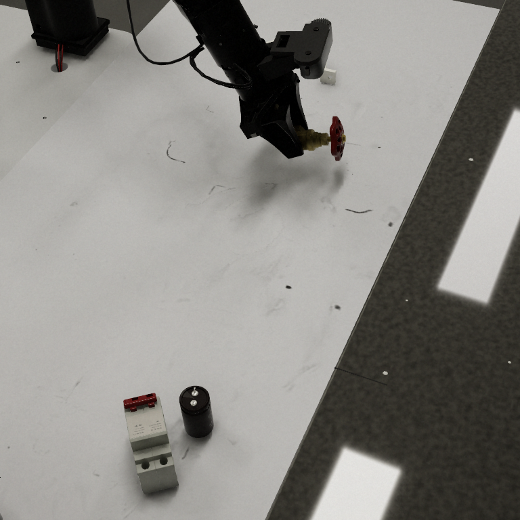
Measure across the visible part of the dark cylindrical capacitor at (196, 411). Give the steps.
True span: about 2.9 cm
Edges: (182, 414), (211, 409)
Apparent span = sqrt((211 - 182)^2 + (414 - 409)^2) = 29 px
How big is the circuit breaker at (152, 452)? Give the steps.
True span: about 8.9 cm
Edges: (139, 396), (161, 489)
Apparent span = sqrt((161 - 139)^2 + (489 - 396)^2) = 96 px
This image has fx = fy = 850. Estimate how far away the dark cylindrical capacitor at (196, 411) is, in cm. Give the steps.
Distance = focal length * true span / apparent span = 850 * 2.9 / 29 = 85.0 cm
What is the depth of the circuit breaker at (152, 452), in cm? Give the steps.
Distance = focal length * true span / apparent span = 850 * 8.9 / 96 = 78.8 cm
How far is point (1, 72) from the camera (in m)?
1.256
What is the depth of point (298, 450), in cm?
69.4
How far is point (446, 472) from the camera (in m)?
0.674
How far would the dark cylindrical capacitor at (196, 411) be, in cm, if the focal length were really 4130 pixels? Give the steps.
Distance = focal length * true span / apparent span = 4130 * 2.9 / 29 = 413.0 cm
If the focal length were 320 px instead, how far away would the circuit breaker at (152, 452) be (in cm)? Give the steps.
Distance = focal length * true span / apparent span = 320 * 8.9 / 96 = 29.7 cm
